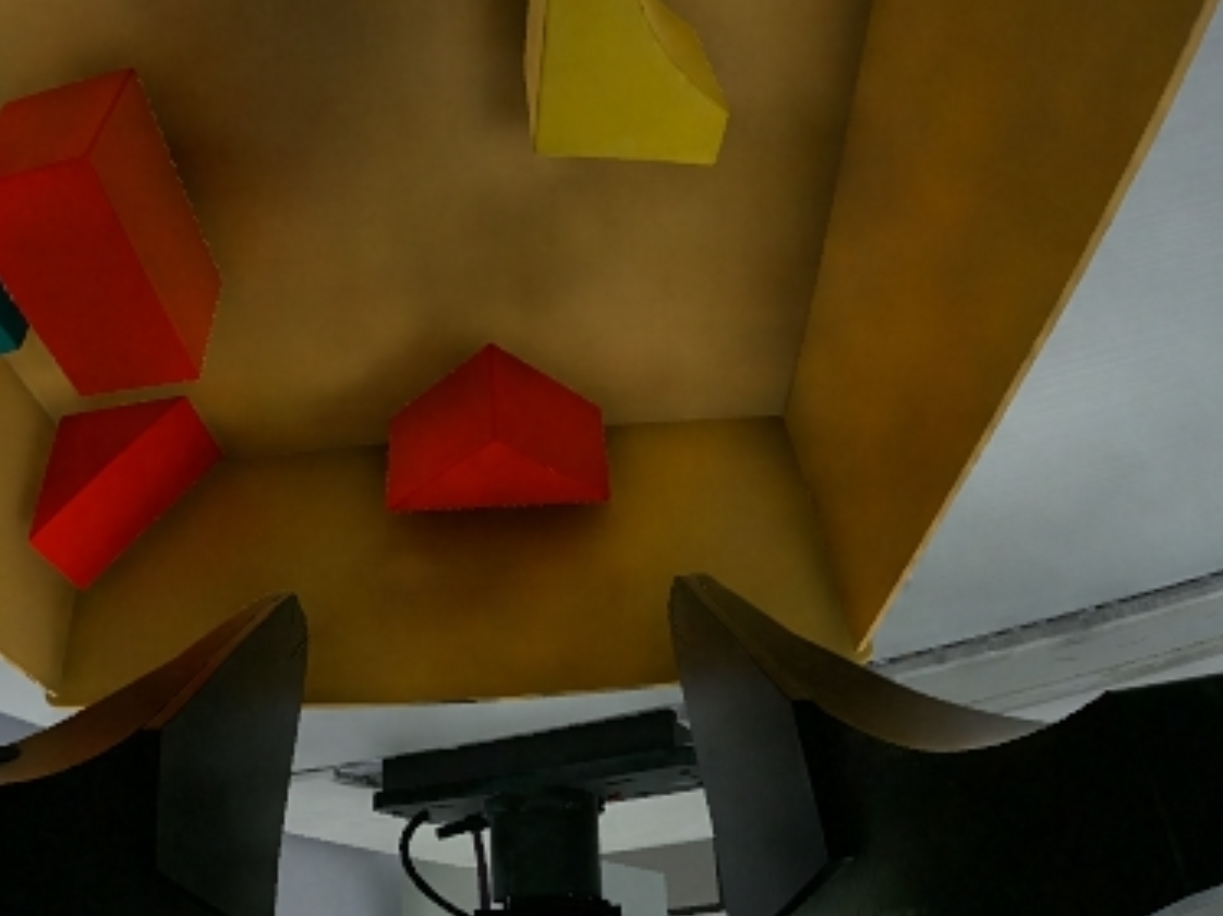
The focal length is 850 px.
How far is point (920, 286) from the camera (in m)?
0.112
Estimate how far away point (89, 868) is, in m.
0.075
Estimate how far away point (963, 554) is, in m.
0.275
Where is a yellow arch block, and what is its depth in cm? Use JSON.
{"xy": [613, 70], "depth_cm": 9.0}
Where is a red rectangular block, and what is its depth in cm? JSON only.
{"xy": [106, 312], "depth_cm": 12.1}
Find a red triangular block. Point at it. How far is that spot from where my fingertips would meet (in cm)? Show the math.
Where the fingertips would meet: at (488, 570), depth: about 14.6 cm
Red triangular block: at (521, 446), depth: about 16.6 cm
Forward = object depth - fingertip depth = 16.6 - 14.6 = 2.0 cm
Right of the fingertips: about 0.6 cm
Down from the fingertips: about -2.4 cm
Distance = sqrt(forward^2 + right^2 + down^2) = sqrt(2.0^2 + 0.6^2 + (-2.4)^2) = 3.2 cm
